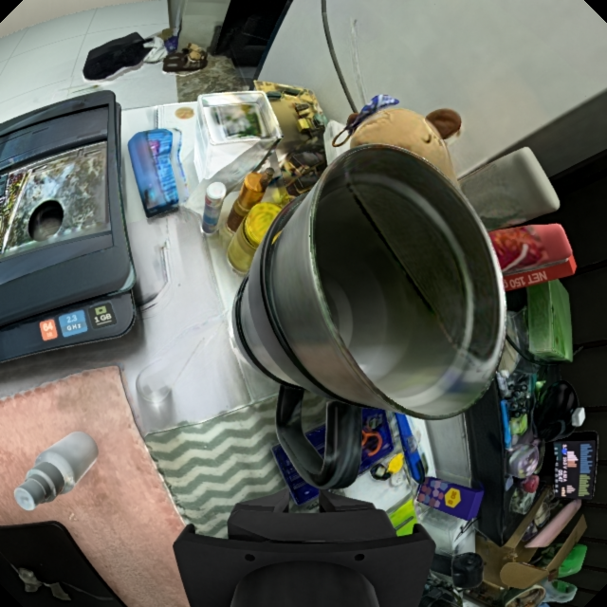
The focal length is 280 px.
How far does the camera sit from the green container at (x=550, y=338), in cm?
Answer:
19.5
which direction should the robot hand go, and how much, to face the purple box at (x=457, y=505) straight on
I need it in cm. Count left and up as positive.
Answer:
(-17.9, -8.8)
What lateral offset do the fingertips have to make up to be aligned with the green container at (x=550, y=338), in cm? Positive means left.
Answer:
-23.1
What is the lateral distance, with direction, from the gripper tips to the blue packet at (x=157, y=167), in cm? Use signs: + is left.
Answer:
+14.2
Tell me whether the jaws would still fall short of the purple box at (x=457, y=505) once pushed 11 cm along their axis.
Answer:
No.
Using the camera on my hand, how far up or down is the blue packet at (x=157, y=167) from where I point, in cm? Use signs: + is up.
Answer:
+27.5
